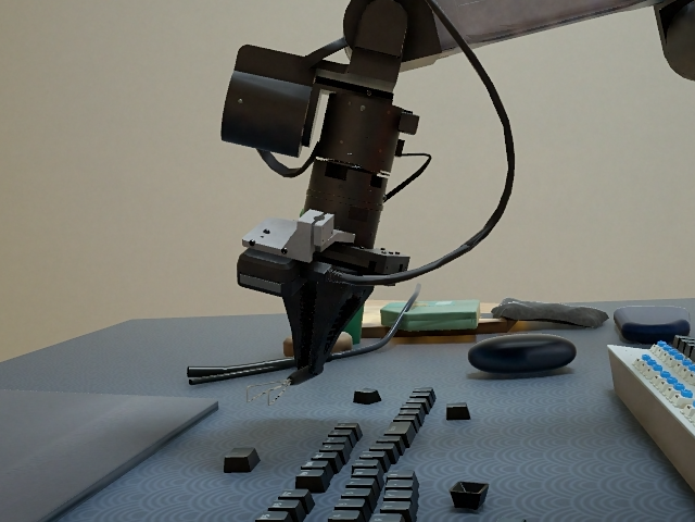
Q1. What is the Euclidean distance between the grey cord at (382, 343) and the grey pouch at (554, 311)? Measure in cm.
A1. Somewhere around 21.7cm.

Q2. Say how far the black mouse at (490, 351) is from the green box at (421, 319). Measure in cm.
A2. Roughly 21.6cm.

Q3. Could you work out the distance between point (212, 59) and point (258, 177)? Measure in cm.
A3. Around 31.7cm, point to point.

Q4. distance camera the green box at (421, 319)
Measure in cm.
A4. 105.1cm from the camera.

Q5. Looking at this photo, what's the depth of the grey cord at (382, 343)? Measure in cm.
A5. Around 102.5cm.

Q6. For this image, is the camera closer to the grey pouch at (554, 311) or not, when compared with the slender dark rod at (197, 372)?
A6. No.

